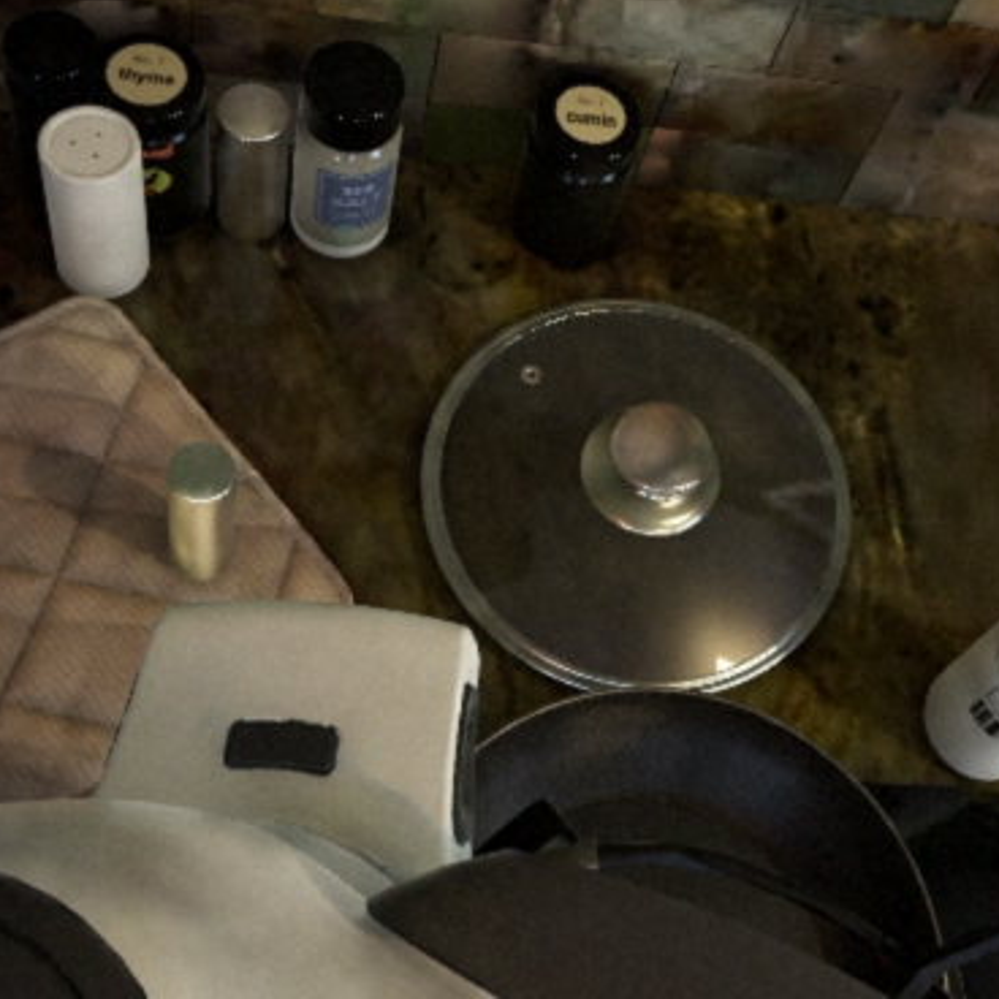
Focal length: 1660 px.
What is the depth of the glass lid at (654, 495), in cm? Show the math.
Physical size ≈ 19.2 cm
Endpoints: (420, 495), (849, 495)
Apparent size = 849 − 420 = 429 px
Depth = focal length × physical size / apparent size = 1660 × 19.2 / 429 = 74.3 cm
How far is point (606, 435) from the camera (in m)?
0.715
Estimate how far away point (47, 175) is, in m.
0.651
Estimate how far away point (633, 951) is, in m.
0.211
